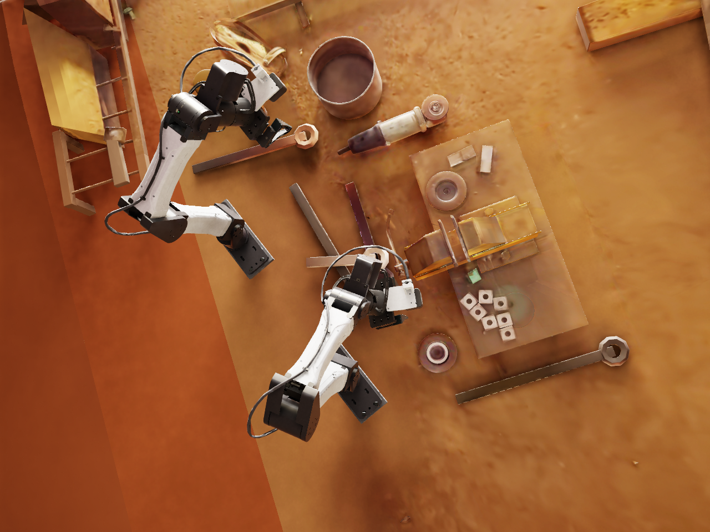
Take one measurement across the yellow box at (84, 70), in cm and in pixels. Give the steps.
True size: about 19.4 cm
Edge pixels: (41, 81), (108, 65)
Size in the image = sqrt((108 - 41)^2 + (81 - 65)^2) = 69 px
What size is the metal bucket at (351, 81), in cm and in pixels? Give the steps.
True size: about 21.7 cm
Edge pixels: (326, 41), (364, 115)
Size in the image = sqrt((364 - 326)^2 + (115 - 41)^2) = 83 px
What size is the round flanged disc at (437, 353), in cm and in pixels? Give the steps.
True size: about 9.9 cm
Edge pixels: (423, 339), (451, 367)
Size in the image = sqrt((451 - 423)^2 + (367 - 339)^2) = 40 px
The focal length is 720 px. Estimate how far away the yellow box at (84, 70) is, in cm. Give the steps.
Depth = focal length * true size / size in the image = 720 * 19.4 / 69 = 202.4 cm
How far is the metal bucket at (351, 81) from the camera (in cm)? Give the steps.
Depth = focal length * true size / size in the image = 720 * 21.7 / 83 = 188.2 cm
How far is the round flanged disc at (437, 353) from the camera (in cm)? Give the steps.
Depth = focal length * true size / size in the image = 720 * 9.9 / 40 = 178.2 cm
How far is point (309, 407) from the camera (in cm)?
131.8
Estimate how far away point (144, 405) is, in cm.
196.5
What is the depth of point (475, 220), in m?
1.628
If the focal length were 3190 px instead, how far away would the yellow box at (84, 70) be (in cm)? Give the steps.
Depth = focal length * true size / size in the image = 3190 * 19.4 / 69 = 896.9 cm
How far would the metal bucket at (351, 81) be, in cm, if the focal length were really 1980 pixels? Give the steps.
Depth = focal length * true size / size in the image = 1980 * 21.7 / 83 = 517.7 cm
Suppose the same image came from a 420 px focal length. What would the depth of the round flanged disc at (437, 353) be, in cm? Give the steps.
Depth = focal length * true size / size in the image = 420 * 9.9 / 40 = 104.0 cm
